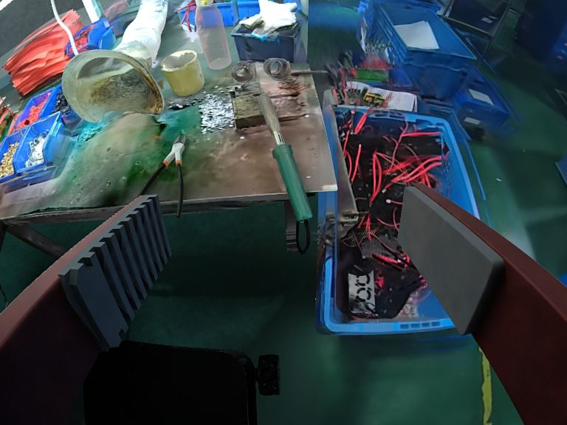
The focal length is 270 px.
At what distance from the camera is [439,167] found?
0.674 meters

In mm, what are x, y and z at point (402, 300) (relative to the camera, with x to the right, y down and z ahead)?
(319, 236, 653)

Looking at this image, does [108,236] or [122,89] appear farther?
[122,89]

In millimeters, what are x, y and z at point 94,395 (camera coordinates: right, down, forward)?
(-593, 575, 569)

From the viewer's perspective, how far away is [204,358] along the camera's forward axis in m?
0.645

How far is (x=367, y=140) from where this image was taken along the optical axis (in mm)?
666

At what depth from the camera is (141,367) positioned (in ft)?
2.048

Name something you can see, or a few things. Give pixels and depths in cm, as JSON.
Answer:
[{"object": "yellowish cup", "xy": [189, 71], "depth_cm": 45.2}, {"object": "translucent plastic bottle", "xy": [214, 45], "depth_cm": 47.3}, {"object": "soldering iron stand", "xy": [240, 99], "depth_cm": 45.6}, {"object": "green handled soldering iron", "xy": [287, 170], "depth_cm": 37.0}, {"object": "fume extractor hood", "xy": [92, 77], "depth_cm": 40.8}]

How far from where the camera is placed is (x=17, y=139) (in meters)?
0.436

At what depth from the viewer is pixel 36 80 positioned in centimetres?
58.3

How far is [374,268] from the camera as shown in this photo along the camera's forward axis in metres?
0.659

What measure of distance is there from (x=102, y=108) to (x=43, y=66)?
49.3cm

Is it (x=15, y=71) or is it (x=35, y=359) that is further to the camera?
(x=15, y=71)

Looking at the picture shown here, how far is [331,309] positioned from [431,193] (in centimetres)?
45.7

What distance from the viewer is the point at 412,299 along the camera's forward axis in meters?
0.655

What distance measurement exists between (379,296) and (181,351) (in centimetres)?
56.1

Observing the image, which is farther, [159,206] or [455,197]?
[455,197]

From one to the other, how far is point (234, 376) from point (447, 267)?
2.398 ft
